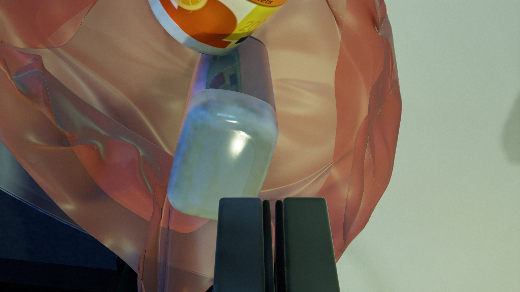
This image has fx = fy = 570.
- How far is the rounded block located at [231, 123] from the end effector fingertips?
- about 5.9 inches
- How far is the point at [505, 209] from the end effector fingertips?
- about 13.4 inches
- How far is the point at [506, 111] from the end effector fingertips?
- about 11.7 inches
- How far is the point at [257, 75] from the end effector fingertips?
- about 7.4 inches
